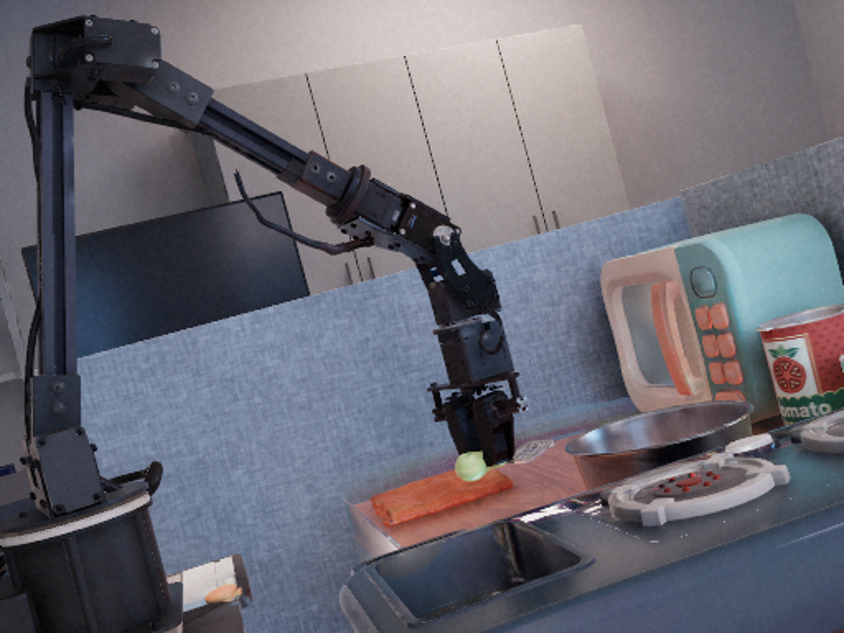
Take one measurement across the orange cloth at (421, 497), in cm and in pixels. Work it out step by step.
Actual size ≈ 10.7 cm
Edge pixels: (376, 512), (501, 473)
Size in pixels = √((501 - 376)² + (512 - 473)²) = 131 px
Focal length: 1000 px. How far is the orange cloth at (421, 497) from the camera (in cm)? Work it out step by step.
Depth = focal length · actual size / size in pixels = 1000 · 10.7 / 131 = 81.7 cm
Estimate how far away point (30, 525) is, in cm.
57.9
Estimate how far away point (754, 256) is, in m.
0.759
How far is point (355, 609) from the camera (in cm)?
43.4
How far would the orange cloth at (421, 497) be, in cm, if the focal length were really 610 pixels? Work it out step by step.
Depth = focal length · actual size / size in pixels = 610 · 10.7 / 131 = 49.8 cm
